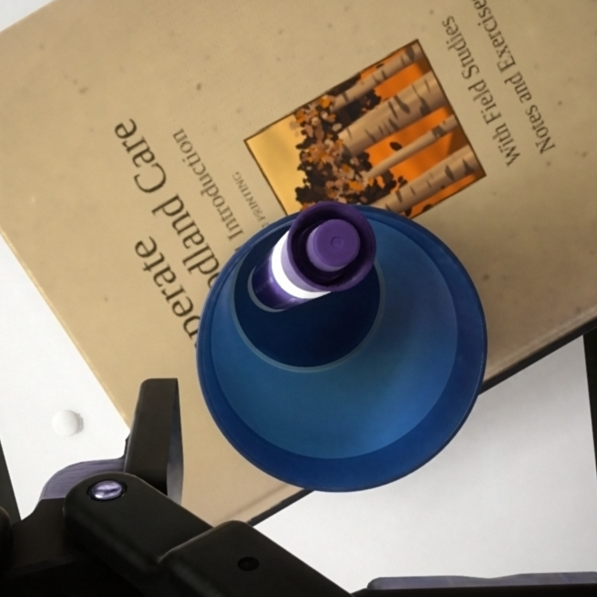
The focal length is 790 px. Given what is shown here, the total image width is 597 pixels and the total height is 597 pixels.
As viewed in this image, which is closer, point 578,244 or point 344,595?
point 344,595

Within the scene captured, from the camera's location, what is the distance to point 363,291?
0.28m

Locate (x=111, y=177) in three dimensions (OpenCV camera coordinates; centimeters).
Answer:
(-6.3, -4.1, 26.7)

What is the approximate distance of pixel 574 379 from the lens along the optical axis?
405 millimetres

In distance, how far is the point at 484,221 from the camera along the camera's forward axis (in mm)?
284

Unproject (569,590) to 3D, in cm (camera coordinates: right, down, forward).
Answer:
(3.3, 3.5, 9.5)

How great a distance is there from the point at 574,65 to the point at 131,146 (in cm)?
15.6

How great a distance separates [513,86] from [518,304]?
78 mm

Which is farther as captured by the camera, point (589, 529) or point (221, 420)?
point (589, 529)

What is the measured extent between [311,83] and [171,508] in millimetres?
193

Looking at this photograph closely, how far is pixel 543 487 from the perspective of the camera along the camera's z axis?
0.41 metres

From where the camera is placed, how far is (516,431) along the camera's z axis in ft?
1.34

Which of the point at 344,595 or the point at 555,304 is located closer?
the point at 344,595

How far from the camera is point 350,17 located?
10.46 inches

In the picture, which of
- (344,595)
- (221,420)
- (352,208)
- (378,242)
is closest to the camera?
(344,595)

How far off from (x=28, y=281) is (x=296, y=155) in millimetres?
166

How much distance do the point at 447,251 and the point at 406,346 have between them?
0.198 ft

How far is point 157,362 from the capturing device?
0.28 m

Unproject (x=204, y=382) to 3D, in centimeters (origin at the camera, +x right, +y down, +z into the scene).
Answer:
(-2.4, 2.1, 19.9)

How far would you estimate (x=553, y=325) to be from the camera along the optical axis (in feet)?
0.97

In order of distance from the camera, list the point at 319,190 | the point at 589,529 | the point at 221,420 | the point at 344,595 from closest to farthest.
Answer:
the point at 344,595 → the point at 221,420 → the point at 319,190 → the point at 589,529

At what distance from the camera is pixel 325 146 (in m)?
0.27

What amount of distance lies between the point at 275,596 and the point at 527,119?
232 millimetres
